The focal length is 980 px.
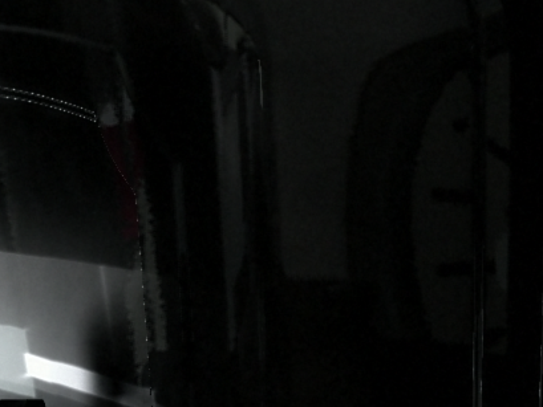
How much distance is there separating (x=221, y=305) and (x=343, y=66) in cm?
3.4

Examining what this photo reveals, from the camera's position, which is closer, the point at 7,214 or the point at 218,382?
the point at 218,382

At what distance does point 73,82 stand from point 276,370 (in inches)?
2.03

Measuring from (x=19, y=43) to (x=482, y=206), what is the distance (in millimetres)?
75

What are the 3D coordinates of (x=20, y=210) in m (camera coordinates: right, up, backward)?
(-0.042, -0.001, -0.167)

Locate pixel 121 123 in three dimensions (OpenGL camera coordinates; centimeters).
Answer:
(-2.1, 1.1, -13.5)

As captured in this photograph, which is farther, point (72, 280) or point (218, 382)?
point (72, 280)

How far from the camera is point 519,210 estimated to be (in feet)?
0.460

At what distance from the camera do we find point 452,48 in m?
0.131

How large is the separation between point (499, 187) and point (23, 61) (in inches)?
2.94

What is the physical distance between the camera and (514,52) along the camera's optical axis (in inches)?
5.32

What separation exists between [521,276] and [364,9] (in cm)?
4.6

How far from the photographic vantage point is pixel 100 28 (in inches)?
5.35

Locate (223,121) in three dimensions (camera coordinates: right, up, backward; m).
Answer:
(-0.006, 0.010, -0.120)

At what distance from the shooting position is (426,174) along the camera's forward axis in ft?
0.435

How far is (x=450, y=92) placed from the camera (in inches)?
5.21

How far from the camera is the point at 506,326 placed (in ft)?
0.469

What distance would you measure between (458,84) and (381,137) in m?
0.014

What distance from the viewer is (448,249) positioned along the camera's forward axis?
137 millimetres

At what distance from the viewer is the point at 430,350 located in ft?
0.453
